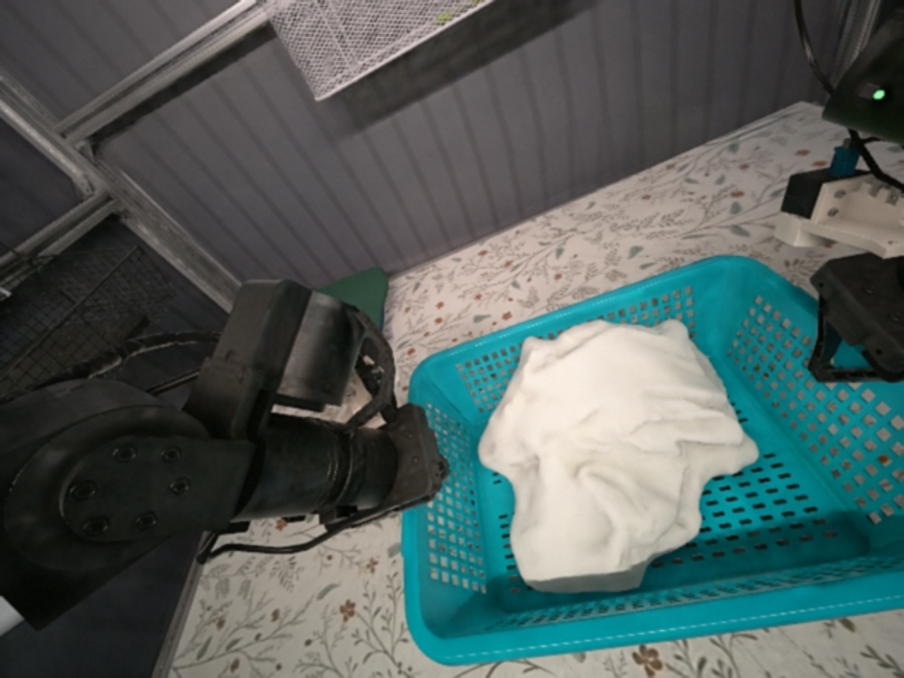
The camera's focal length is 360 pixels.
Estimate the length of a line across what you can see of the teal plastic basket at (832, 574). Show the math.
Real size ≈ 27.5 cm
Opposite edges: (627, 285), (672, 640)
Size in pixels = √((672 - 627)² + (640 - 285)²) = 358 px
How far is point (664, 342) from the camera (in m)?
0.337
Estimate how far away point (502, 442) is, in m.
0.343
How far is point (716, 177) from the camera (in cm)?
58.7
